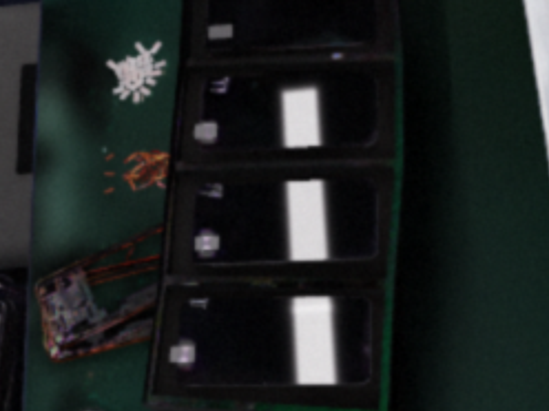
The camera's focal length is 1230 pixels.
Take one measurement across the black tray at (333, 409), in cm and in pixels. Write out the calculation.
Physical size: about 21.2 cm
Opposite edges: (170, 132), (404, 146)
Apparent size = sqrt((404 - 170)^2 + (146 - 132)^2) = 234 px
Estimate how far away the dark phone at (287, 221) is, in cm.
107.7
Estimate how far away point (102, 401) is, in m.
1.25
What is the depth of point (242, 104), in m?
1.13
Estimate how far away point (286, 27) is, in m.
1.16
